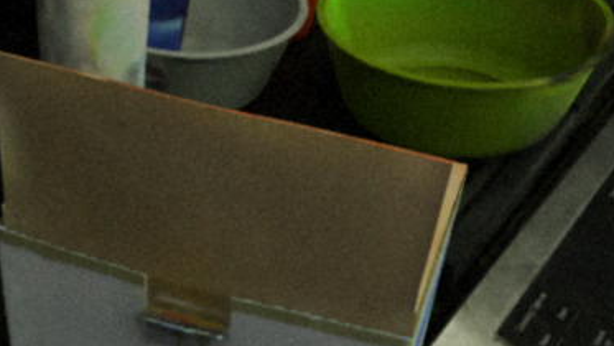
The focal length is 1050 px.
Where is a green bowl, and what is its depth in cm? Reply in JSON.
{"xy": [458, 42], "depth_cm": 81.3}
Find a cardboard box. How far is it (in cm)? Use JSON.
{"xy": [185, 269], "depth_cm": 35.7}
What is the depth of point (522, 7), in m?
0.781
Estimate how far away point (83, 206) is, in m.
0.358
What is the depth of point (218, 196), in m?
0.332
